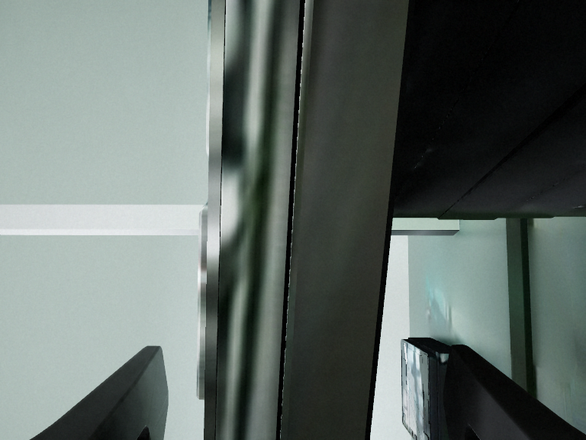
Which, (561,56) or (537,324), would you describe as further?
(537,324)

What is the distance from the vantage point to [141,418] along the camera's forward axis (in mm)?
98

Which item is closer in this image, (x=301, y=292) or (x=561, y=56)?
(x=301, y=292)

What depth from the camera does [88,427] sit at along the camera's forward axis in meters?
0.080

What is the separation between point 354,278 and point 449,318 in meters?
0.920

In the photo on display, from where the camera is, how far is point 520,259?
2.071 ft

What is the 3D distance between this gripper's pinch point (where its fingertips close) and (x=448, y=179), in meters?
0.121

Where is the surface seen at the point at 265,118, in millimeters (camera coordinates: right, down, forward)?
(-4, -14, 85)

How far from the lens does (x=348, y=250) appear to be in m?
0.085

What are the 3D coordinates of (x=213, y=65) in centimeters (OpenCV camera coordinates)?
(-1.1, -2.1, 8.3)

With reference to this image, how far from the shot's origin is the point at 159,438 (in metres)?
0.110

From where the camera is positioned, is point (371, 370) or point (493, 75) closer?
point (371, 370)

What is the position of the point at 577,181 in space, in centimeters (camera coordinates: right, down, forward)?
(10.0, -1.4, 21.2)

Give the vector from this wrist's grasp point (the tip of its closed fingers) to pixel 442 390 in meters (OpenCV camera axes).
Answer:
(0.210, 0.214, 0.739)

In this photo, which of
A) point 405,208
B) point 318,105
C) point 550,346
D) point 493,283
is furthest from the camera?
point 493,283

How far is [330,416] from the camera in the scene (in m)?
0.092

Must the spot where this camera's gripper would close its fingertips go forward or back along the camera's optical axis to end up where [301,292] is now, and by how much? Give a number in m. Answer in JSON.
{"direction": "back", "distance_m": 0.030}

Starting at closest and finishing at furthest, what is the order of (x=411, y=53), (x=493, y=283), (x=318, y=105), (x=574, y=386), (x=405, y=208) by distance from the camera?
(x=318, y=105)
(x=411, y=53)
(x=405, y=208)
(x=574, y=386)
(x=493, y=283)

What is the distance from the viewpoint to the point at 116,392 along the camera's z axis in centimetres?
9.1

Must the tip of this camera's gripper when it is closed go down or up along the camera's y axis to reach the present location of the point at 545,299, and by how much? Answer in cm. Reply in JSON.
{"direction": "down", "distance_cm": 4.8}

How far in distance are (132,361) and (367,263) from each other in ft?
0.151

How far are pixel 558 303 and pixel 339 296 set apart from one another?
1.740 ft

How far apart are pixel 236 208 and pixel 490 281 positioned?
2.358 feet

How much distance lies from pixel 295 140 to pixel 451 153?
0.363 ft

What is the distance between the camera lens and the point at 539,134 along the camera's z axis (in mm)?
163

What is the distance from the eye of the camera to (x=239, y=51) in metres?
0.082

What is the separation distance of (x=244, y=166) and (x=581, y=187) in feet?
0.576
